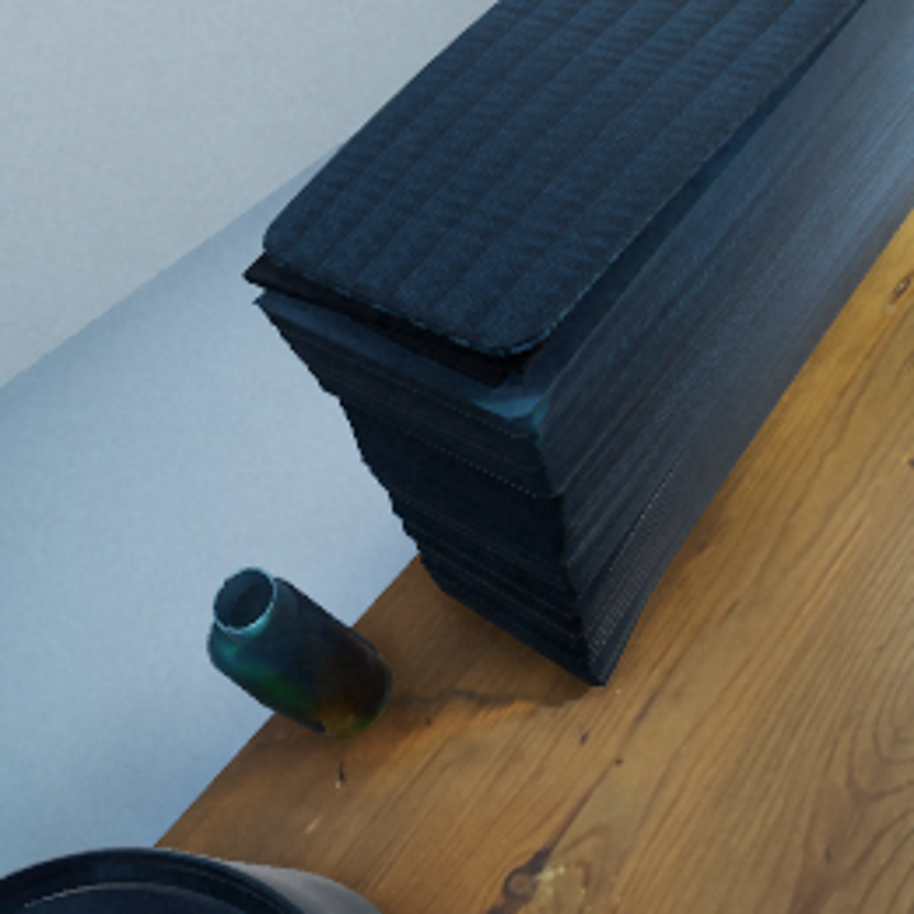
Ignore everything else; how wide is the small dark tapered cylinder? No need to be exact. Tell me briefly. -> About 4cm.
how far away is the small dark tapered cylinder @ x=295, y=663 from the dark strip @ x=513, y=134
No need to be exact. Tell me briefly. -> Estimated: 19cm.
